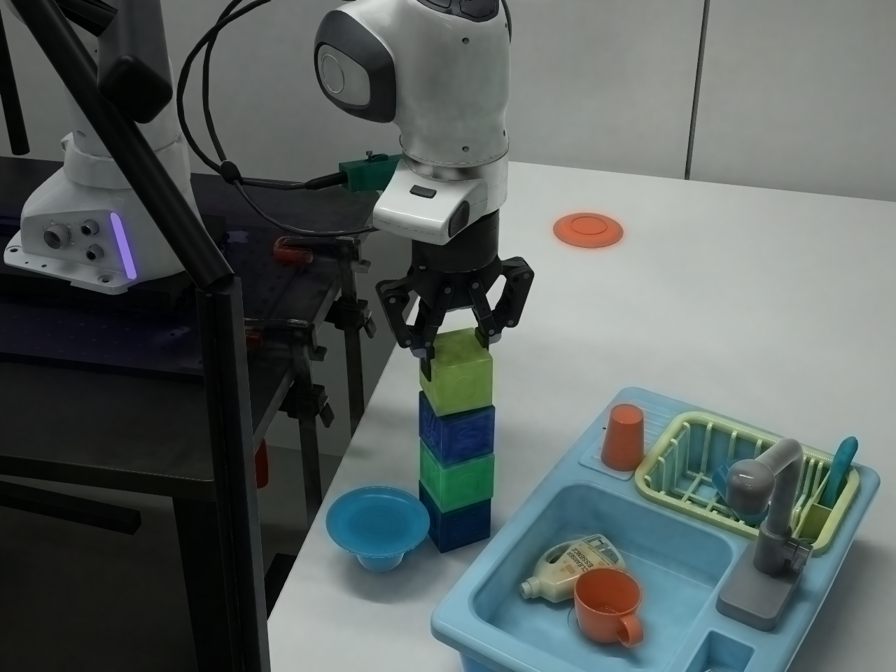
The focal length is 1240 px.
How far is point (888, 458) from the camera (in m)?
1.331
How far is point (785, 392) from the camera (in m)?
1.429
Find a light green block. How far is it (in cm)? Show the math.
Location: (472, 376)
Edge pixels: (448, 331), (464, 410)
Apparent span = √((464 - 448)² + (410 - 331)²) = 81 px
Real span ≈ 7.4 cm
Depth = focal length × real span / apparent span = 1240 × 7.4 / 81 = 113.3 cm
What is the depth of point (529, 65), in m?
1.834
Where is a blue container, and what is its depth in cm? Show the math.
Location: (404, 524)
Edge pixels: (325, 521), (429, 521)
Apparent span = 429 - 325 = 104 px
Real span ≈ 9.8 cm
Depth = focal length × real span / apparent span = 1240 × 9.8 / 104 = 116.8 cm
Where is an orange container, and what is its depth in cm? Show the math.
Location: (599, 598)
Edge pixels: (607, 567), (609, 642)
Apparent span = √((609 - 607)² + (642 - 567)²) = 75 px
Real span ≈ 6.4 cm
Depth = focal length × real span / apparent span = 1240 × 6.4 / 75 = 105.8 cm
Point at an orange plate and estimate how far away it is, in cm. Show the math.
Location: (609, 233)
Edge pixels: (553, 230), (622, 230)
Apparent span = 622 - 553 = 69 px
Real span ≈ 9.7 cm
Depth = focal length × real span / apparent span = 1240 × 9.7 / 69 = 174.3 cm
